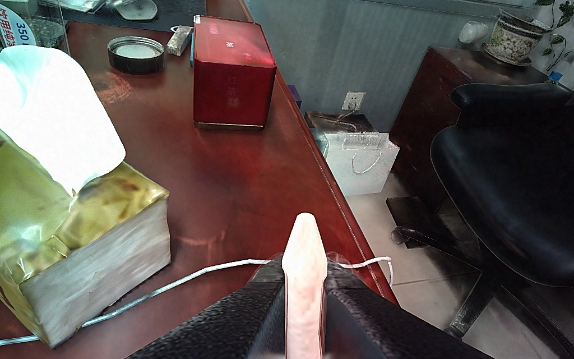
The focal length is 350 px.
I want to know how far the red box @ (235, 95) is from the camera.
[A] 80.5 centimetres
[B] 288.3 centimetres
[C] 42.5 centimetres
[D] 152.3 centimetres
C
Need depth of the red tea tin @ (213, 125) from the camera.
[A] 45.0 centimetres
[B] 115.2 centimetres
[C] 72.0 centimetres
A
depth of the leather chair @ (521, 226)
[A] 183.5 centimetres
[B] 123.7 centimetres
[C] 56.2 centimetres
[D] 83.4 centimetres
D
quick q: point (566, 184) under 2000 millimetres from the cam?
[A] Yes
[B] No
A
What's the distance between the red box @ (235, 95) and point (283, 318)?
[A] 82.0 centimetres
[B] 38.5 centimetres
B
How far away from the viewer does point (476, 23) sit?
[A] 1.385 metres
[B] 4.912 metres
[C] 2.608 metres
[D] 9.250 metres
A
